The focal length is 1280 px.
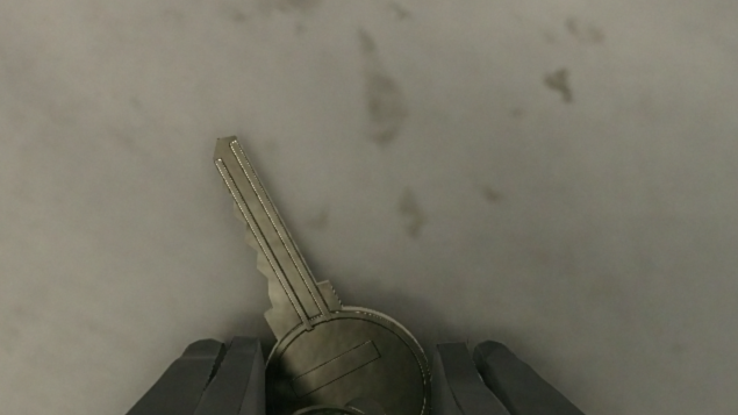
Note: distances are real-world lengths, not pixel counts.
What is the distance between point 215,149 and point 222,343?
2.2 centimetres

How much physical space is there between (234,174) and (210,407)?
0.039 meters

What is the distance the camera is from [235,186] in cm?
14.7

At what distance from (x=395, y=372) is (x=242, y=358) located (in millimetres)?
25

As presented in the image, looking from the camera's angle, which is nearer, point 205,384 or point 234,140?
point 205,384

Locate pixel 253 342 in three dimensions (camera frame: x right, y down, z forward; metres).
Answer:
(-0.013, 0.015, 0.140)

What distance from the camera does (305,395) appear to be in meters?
0.151

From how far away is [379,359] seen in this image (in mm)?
151

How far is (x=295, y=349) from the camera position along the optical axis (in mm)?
150

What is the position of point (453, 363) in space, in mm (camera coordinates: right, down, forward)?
(9, 16, 136)

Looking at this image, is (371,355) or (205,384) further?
(371,355)

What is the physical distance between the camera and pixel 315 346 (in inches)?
5.92

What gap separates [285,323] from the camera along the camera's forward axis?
15.0 centimetres

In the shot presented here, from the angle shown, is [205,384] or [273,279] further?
[273,279]

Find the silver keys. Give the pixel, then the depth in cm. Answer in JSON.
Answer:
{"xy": [306, 407], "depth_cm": 15.2}

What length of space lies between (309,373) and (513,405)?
0.121ft

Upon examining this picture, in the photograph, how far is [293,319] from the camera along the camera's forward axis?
0.492 ft

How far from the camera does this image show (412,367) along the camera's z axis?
15.1 centimetres
